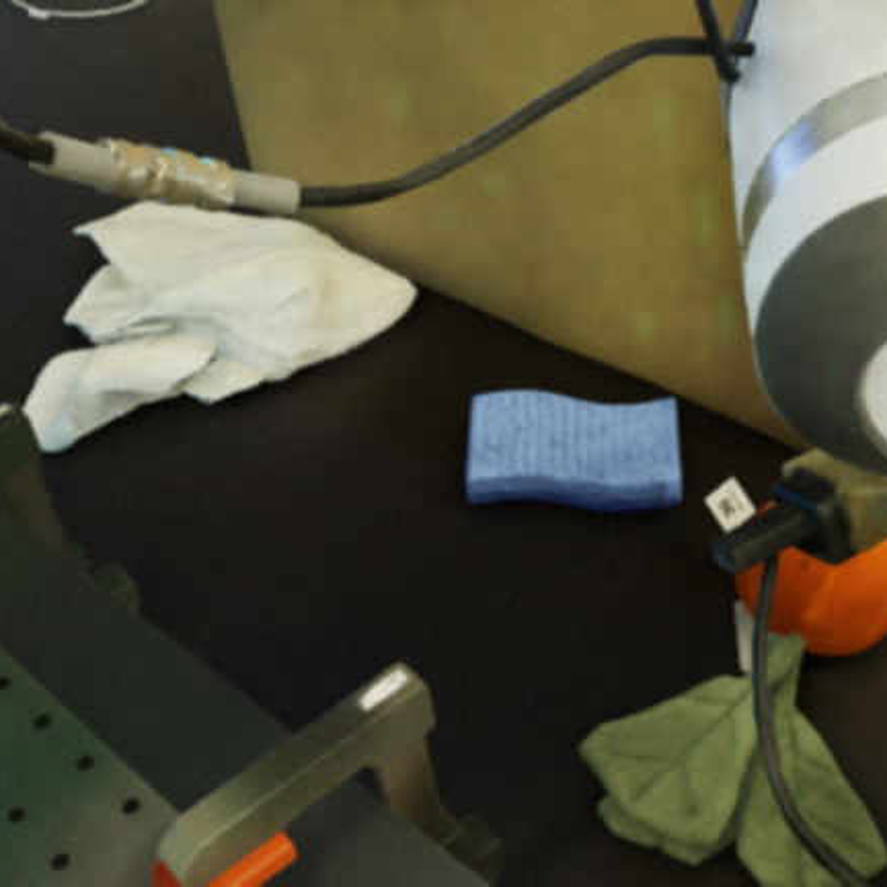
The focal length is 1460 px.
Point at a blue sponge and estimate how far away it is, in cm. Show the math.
Pixel: (643, 438)
Edge pixels: (468, 444), (679, 457)
Size in pixels = sqrt((679 - 468)^2 + (457 - 444)^2) = 211 px
Actual size ≈ 11.0 cm
Distance from the camera = focal length * actual size / size in pixels = 1460 * 11.0 / 211 = 76.1 cm
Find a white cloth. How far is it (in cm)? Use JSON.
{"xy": [267, 288], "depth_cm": 82.5}
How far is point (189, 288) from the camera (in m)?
0.828
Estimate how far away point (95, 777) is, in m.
0.479
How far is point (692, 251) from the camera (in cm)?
74.5
